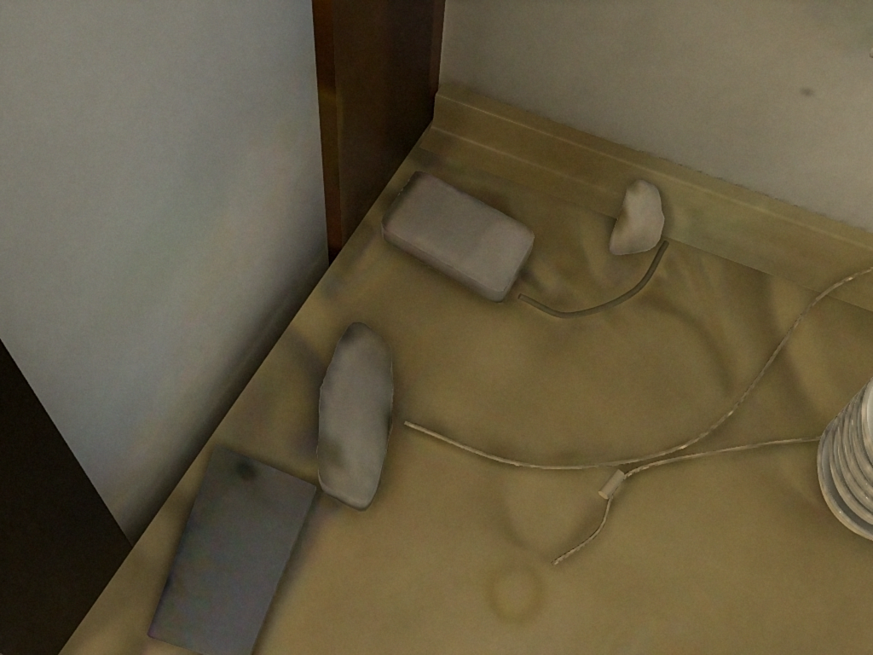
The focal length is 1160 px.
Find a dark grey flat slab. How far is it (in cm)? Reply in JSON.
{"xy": [220, 561], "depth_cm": 87.5}
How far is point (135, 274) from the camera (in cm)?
70.4
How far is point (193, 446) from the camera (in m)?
0.95
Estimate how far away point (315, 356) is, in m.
0.97
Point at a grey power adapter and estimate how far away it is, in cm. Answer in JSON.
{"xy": [450, 238], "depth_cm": 99.4}
